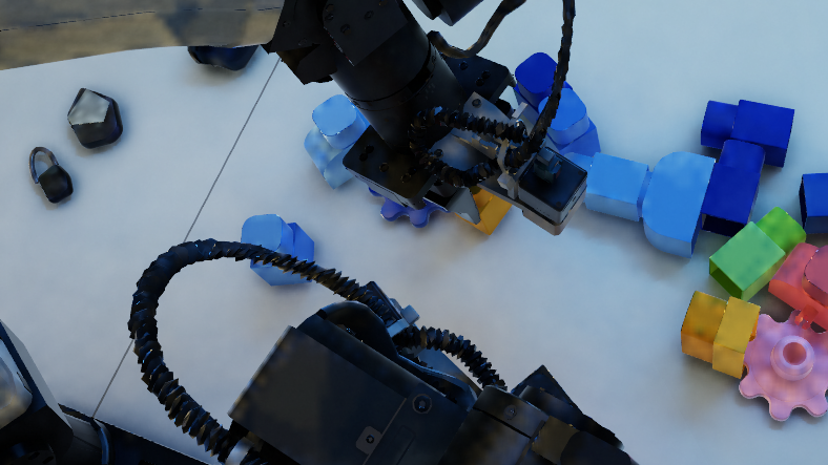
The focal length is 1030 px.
Jaw opening for the round light blue block at pixel (681, 176)? I need it in mm. Answer in a sentence.

The round light blue block at pixel (681, 176) has a width of 41 mm.

Find the distance between the small black padlock at pixel (54, 187) and the round light blue block at pixel (681, 176). I need it in mm. Answer in a sentence.

The real-world distance between the small black padlock at pixel (54, 187) and the round light blue block at pixel (681, 176) is approximately 469 mm.

The round light blue block at pixel (681, 176), length end to end? I need it in mm. Answer in a sentence.

Lengthwise, the round light blue block at pixel (681, 176) comes in at around 68 mm.

What's the distance to the pink gear at pixel (794, 376) from the camera position? I need it in mm. Answer in a sentence.

The pink gear at pixel (794, 376) has a depth from the camera of 619 mm.

